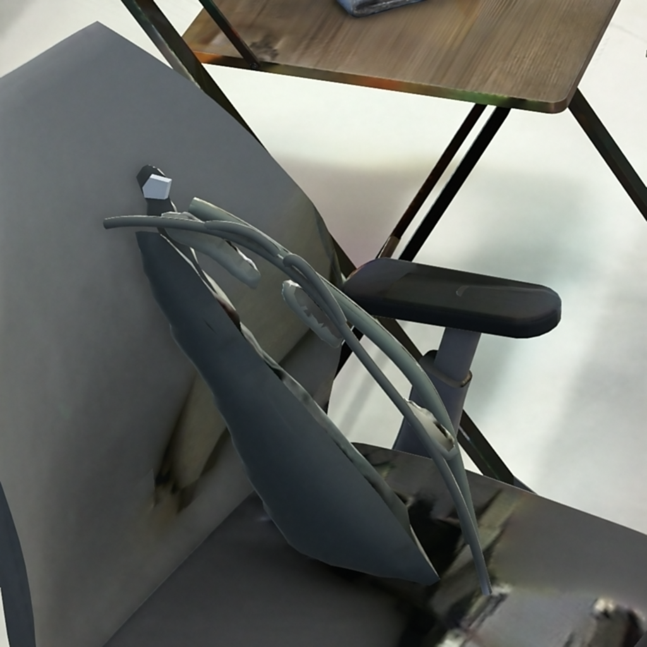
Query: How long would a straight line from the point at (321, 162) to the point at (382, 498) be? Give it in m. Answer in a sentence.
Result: The vector from the point at (321, 162) to the point at (382, 498) has a length of 1.60 m.
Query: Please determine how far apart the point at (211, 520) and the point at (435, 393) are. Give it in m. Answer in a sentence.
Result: Measured in 3D, the distance from the point at (211, 520) to the point at (435, 393) is 0.38 m.
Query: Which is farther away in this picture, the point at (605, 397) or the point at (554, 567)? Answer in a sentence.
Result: From the camera's viewpoint, the farther of the point at (605, 397) and the point at (554, 567) is the point at (605, 397).
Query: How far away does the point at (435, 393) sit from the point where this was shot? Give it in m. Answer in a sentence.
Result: In camera coordinates, the point at (435, 393) has a depth of 2.40 m.
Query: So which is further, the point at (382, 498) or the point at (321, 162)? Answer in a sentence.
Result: For the point at (382, 498) versus the point at (321, 162), the deeper object is the point at (321, 162).
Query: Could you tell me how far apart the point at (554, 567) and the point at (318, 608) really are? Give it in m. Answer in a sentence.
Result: The real-world distance between the point at (554, 567) and the point at (318, 608) is approximately 0.23 m.
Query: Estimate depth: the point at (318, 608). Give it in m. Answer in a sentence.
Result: The z-distance from the camera to the point at (318, 608) is 2.49 m.
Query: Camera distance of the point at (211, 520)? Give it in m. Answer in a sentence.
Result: The camera sees the point at (211, 520) at a depth of 2.68 m.
